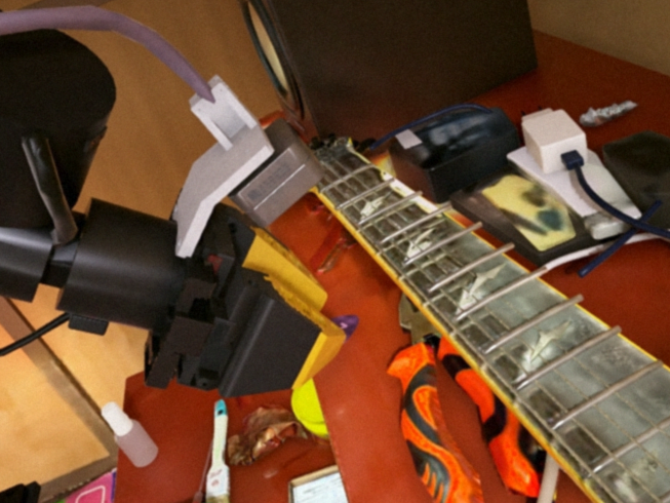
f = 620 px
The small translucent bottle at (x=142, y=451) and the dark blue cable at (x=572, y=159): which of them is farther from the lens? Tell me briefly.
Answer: That would be the small translucent bottle.
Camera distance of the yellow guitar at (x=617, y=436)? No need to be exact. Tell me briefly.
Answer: It's 20 cm away.
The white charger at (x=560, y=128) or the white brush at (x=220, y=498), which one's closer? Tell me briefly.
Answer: That's the white charger.
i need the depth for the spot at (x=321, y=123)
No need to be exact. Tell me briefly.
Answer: Maybe 54 cm.
